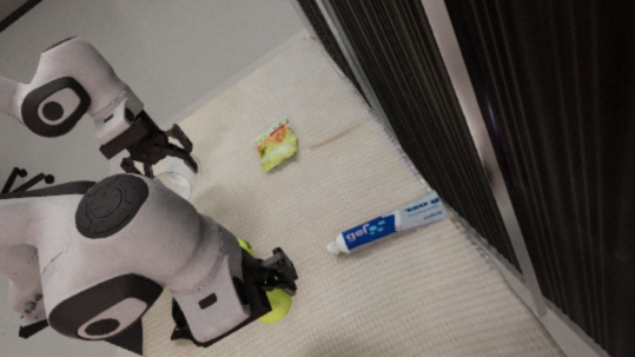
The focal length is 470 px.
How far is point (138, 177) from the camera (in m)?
0.439
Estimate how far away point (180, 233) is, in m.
0.444
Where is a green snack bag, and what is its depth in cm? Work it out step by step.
Position in the image: (270, 151)
Edge pixels: (259, 156), (292, 134)
Apparent size = sqrt((292 - 259)^2 + (156 - 134)^2) = 40 px
Real size ≈ 8.8 cm
Depth = focal length * real size / apparent size = 470 * 8.8 / 40 = 103.4 cm
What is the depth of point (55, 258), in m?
0.462
